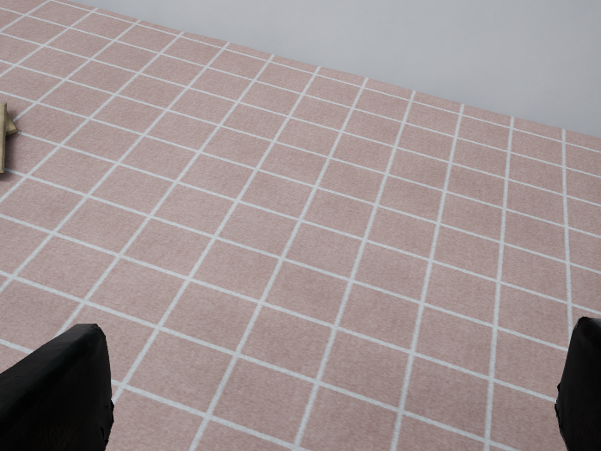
lateral delta fingertips to pixel <398, 382>
[millimetres] Right 43 mm.
Tell me the sideways offset of pixel <346, 169> relative to the end effector. [millimetres] Right 21 mm.
Tell me whether the jaws would still fall short of pixel <452, 319> once pushed 500 mm along their axis. (Y/N) N.
Tell me the sideways offset of pixel <452, 319> relative to the end effector. [millimetres] Right 82 mm.
Pixel <398, 382>: still ahead of the fingertips after they advance 400 mm in the direction they face? (Y/N) N.
Would moving the gripper 600 mm in its pointing direction leave it still before pixel <346, 169>? (Y/N) N.
